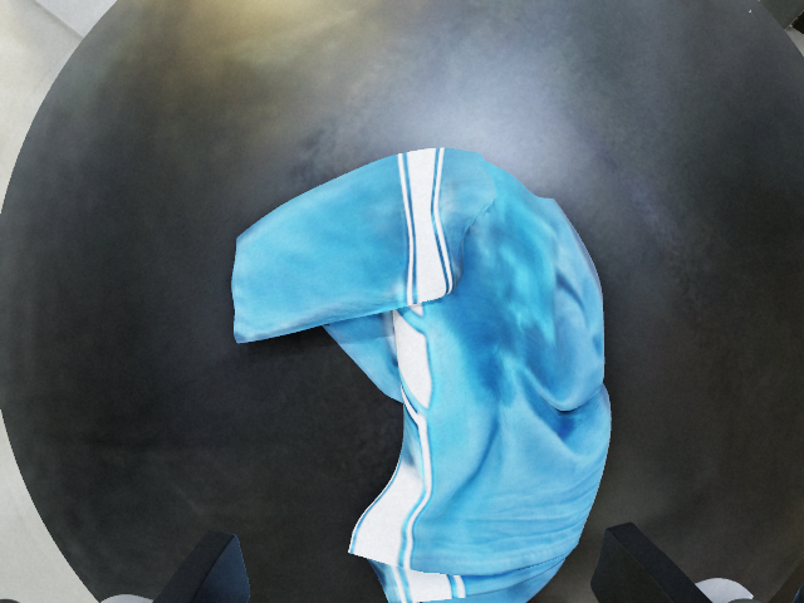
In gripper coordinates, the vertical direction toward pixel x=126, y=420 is down.
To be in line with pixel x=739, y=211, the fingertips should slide 24.4cm right.
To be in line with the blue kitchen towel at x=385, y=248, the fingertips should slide 1.6cm left.
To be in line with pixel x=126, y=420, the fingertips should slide 23.4cm left.
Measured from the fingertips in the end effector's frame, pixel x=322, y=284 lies 5.2cm left, 7.1cm up and 13.5cm forward.
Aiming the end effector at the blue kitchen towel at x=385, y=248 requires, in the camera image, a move up.
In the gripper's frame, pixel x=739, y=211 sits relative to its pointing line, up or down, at 12.8cm up.
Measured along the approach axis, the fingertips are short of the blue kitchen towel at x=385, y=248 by 12.9cm.
